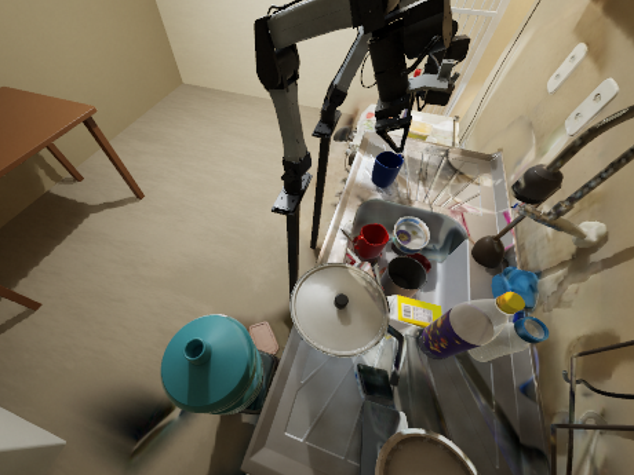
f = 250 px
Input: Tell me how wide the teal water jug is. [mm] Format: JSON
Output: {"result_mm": 339}
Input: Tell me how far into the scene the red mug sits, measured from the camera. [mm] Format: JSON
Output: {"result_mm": 858}
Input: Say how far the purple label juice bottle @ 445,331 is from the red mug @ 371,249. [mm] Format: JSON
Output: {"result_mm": 395}
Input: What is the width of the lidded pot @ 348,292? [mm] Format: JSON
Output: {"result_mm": 187}
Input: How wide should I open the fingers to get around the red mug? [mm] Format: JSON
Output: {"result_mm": 98}
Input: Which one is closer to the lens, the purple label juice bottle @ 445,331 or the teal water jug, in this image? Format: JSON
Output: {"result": "purple label juice bottle"}
